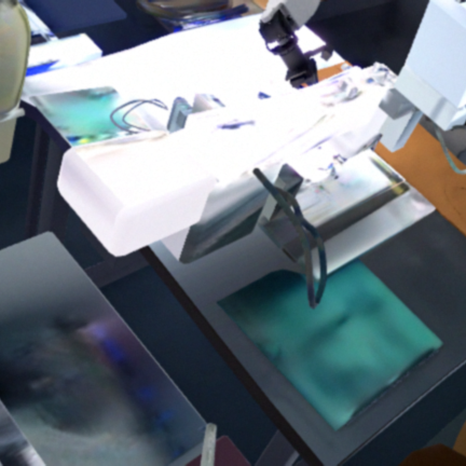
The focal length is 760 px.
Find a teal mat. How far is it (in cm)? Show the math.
Location: (306, 351)
Edge pixels: (281, 269), (391, 389)
Size in the image = √((391 - 281)² + (389 - 269)²) = 163 px
Physical size ≈ 34.9 cm
Distance = focal length × physical size / size in the image = 760 × 34.9 / 163 = 162.7 cm
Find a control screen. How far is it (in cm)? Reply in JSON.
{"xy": [456, 55], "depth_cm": 154.2}
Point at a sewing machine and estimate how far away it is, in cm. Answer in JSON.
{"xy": [219, 142], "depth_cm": 141.4}
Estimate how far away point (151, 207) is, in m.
1.342
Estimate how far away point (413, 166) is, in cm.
207.6
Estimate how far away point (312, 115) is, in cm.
158.2
